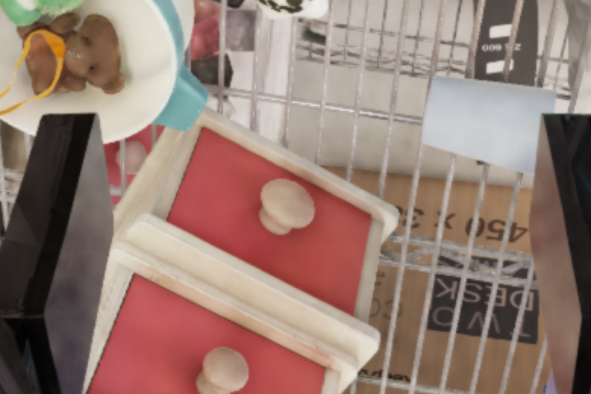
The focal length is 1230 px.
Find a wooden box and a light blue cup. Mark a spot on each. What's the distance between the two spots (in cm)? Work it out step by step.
Wooden box: pixel (272, 217), depth ≈ 67.6 cm
Light blue cup: pixel (509, 117), depth ≈ 65.3 cm
Difference across the image ≈ 13.9 cm
Depth difference = 67.6 - 65.3 = 2.3 cm
Distance = sqrt(difference across the image^2 + depth difference^2) = sqrt(13.9^2 + 2.3^2) = 14.1 cm
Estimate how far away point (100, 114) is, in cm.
69.2
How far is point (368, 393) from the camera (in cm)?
136.5
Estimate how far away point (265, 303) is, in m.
0.657
